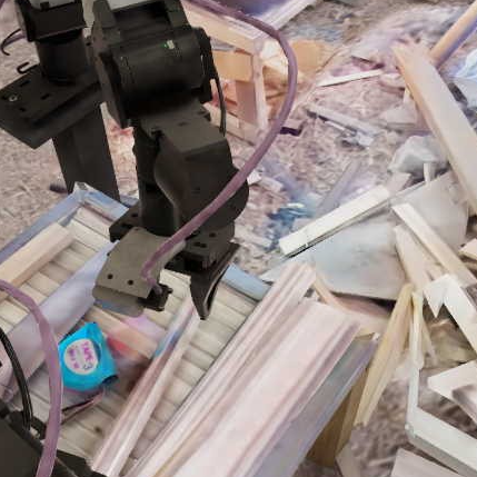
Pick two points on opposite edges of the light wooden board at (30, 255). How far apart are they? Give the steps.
True size ≈ 3.2 cm
Endpoints: (23, 246), (41, 269)
Apparent size = √((41 − 23)² + (269 − 246)²) = 29 px
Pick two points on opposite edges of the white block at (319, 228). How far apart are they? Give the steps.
True size ≈ 22.9 cm
Endpoints: (277, 252), (388, 191)
Apparent size = √((388 − 277)² + (252 − 191)²) = 127 px
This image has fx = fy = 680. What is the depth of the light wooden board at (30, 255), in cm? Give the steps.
Distance = focal length × true size ÷ apparent size = 680 × 3.2 ÷ 29 = 75.0 cm
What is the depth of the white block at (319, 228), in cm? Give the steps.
Distance = focal length × true size ÷ apparent size = 680 × 22.9 ÷ 127 = 122.6 cm
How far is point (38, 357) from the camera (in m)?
0.683
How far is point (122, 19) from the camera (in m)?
0.520
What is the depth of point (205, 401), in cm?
66.0
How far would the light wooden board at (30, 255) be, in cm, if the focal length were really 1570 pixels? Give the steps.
Distance = focal length × true size ÷ apparent size = 1570 × 3.2 ÷ 29 = 173.2 cm
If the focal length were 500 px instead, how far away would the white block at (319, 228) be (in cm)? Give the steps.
Distance = focal length × true size ÷ apparent size = 500 × 22.9 ÷ 127 = 90.2 cm
